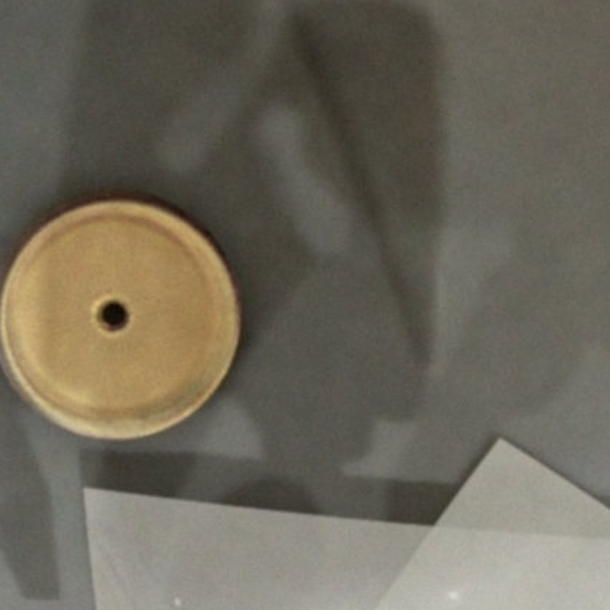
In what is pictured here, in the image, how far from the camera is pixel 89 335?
0.330 ft

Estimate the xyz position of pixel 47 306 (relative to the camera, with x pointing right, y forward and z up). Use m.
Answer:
(-0.041, 0.099, 0.000)

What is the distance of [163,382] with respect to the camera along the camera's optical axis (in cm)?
10.3

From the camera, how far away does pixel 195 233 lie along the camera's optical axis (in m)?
0.10

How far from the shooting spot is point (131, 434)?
0.10m

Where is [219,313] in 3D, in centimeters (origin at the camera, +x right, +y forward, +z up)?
(-1.4, 10.5, -0.1)

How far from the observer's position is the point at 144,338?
0.10 metres

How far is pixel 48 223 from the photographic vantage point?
100 mm

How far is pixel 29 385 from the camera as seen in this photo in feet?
0.33

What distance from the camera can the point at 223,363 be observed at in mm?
107

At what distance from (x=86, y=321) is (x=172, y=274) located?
16 mm

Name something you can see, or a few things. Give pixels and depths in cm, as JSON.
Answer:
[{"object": "tan disc", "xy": [115, 367], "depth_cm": 10.2}]
